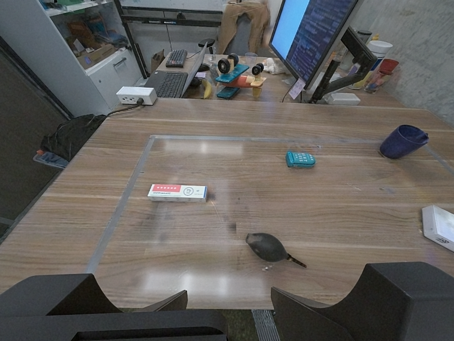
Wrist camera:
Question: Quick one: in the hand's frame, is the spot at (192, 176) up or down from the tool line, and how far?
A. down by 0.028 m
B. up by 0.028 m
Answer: B.

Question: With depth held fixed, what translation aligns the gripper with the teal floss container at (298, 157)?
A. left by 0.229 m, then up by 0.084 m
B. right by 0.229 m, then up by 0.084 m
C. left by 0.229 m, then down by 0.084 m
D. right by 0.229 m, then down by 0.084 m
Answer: B.

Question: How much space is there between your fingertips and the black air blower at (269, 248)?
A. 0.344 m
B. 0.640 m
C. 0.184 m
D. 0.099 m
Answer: C.

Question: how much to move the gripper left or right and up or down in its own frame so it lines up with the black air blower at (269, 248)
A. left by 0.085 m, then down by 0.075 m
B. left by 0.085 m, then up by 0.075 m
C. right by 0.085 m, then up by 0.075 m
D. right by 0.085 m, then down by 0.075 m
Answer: D.

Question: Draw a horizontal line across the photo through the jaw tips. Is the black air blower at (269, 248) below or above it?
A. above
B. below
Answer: A.

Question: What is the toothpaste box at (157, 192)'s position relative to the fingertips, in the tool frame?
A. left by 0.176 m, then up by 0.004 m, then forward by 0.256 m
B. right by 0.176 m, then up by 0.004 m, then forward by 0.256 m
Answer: A.

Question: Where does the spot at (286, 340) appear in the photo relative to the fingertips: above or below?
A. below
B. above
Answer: A.

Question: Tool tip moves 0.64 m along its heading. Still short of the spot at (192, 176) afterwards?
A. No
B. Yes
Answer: A.

